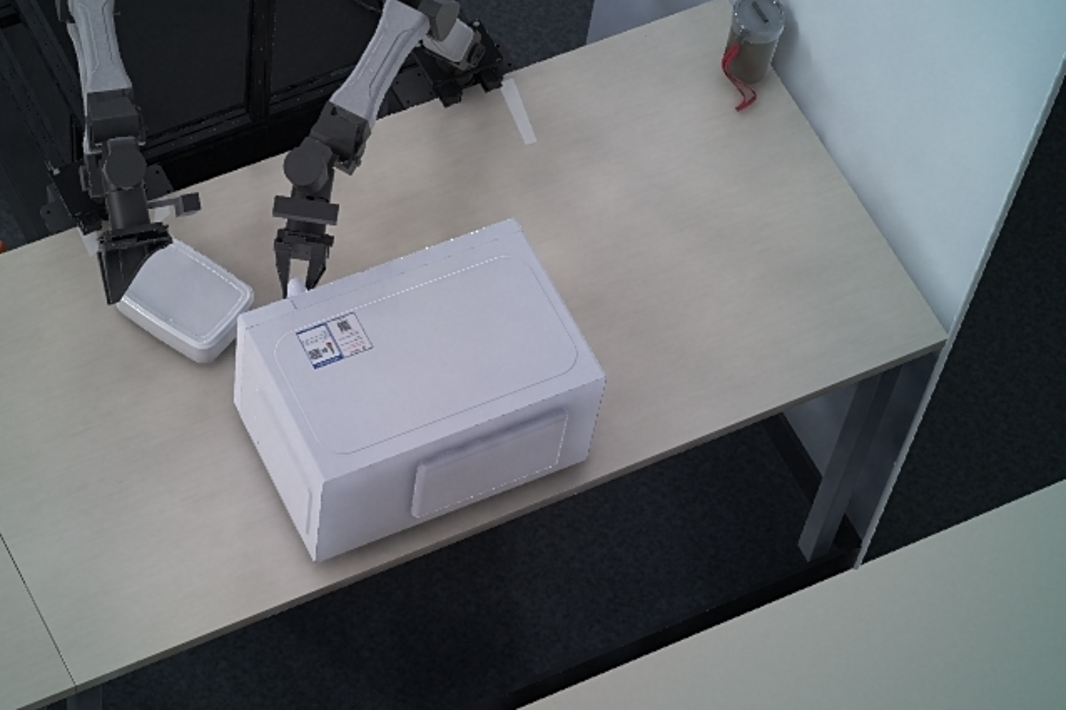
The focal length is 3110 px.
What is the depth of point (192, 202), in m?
4.40
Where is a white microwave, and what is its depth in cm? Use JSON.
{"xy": [475, 411], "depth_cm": 427.1}
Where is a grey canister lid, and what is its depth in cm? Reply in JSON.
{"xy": [752, 22], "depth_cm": 482.0}
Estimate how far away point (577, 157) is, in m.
4.83
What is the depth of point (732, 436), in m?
5.45
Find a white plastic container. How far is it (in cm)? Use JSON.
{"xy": [184, 346], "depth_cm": 455.3}
